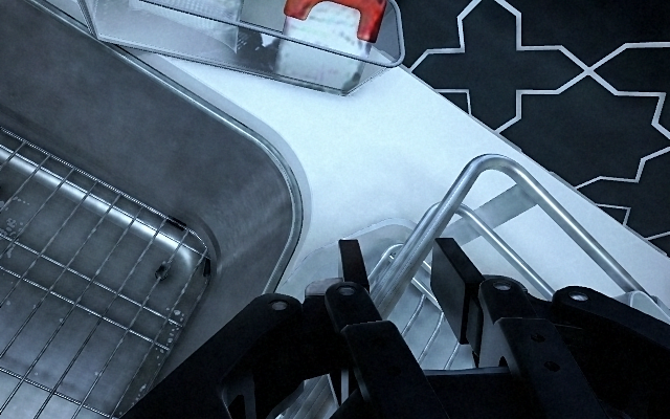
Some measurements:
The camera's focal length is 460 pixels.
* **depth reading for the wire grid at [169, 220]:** 51.2 centimeters
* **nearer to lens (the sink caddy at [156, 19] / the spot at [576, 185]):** the sink caddy at [156, 19]
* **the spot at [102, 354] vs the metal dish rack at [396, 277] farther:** the spot at [102, 354]
